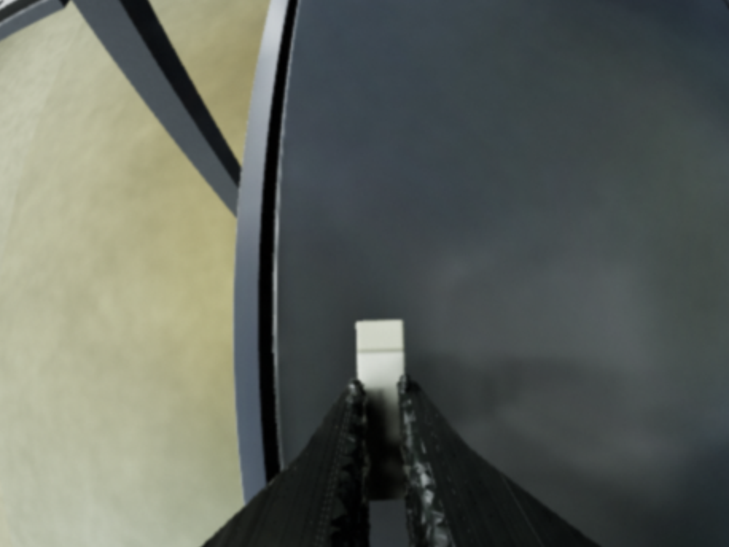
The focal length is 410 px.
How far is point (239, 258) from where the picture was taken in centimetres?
14.9

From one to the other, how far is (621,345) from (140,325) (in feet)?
3.74

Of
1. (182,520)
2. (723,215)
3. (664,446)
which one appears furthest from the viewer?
(182,520)

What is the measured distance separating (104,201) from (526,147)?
1.32m

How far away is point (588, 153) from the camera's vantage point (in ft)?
0.46

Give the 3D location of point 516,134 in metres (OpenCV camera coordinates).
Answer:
(0.055, -0.053, 0.141)

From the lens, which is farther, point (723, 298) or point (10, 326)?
point (10, 326)

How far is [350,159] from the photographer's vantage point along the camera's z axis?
139 millimetres

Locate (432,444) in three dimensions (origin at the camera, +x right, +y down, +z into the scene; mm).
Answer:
(10, 27, 61)

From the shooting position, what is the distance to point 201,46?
1251mm

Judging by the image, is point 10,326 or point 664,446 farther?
point 10,326

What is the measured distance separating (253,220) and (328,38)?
83 mm

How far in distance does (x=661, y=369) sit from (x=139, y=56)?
0.46 metres

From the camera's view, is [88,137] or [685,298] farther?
[88,137]

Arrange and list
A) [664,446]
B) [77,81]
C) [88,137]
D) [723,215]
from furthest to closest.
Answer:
[77,81]
[88,137]
[723,215]
[664,446]

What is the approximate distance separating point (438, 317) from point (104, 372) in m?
1.17

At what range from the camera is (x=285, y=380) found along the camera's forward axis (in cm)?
12.2

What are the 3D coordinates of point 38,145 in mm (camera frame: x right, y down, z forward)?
(-1241, -510, 1195)

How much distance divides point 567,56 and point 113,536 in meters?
1.37

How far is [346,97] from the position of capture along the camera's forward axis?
146 millimetres

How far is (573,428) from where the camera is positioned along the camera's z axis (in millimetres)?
115

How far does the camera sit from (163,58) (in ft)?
1.17

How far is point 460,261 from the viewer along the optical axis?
0.13 meters
